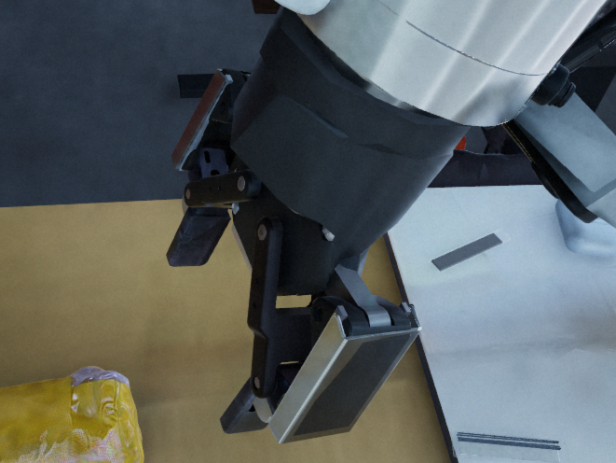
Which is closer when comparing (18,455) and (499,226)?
(18,455)

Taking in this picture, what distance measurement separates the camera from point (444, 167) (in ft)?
1.764

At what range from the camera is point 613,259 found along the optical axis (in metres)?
0.499

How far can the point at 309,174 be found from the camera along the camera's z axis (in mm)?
211

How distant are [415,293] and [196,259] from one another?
17.4cm

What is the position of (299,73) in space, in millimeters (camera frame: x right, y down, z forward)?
(-2, -47, 201)

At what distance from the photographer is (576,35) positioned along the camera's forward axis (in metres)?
0.187

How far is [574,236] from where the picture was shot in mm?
487

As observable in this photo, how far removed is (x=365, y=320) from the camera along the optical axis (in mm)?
218

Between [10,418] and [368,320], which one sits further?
[10,418]

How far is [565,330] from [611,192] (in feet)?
0.813

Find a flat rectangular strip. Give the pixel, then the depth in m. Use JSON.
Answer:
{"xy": [512, 449], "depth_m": 0.384}

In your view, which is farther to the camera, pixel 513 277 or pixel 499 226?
pixel 499 226

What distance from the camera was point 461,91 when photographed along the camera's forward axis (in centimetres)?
18.2

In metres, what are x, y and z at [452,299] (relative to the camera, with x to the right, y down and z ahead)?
(0.097, 0.045, 0.458)

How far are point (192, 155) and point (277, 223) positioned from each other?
3.30 inches

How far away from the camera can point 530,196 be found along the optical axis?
53.6 cm

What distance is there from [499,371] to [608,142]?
0.229m
